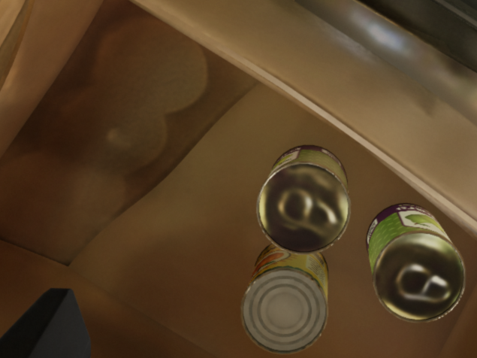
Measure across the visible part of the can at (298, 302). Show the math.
Physical span ≈ 5.3 cm
Edge pixels: (244, 292), (328, 308)
Apparent span = sqrt((328 - 244)^2 + (308 - 292)^2) = 86 px
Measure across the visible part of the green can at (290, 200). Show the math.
Physical span ≈ 5.6 cm
Edge pixels: (256, 200), (349, 200)
Apparent span = 349 - 256 = 93 px
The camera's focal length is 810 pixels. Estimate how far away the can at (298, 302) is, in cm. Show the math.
Distance = focal length * physical span / apparent span = 810 * 5.3 / 86 = 49.9 cm
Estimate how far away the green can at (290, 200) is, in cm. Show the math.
Distance = focal length * physical span / apparent span = 810 * 5.6 / 93 = 48.8 cm
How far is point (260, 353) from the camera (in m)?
0.60
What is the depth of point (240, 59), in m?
0.39
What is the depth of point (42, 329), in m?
0.10
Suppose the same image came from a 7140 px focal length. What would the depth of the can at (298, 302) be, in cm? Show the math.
Distance = focal length * physical span / apparent span = 7140 * 5.3 / 86 = 440.0 cm
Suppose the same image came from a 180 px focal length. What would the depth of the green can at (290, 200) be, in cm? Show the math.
Distance = focal length * physical span / apparent span = 180 * 5.6 / 93 = 10.8 cm
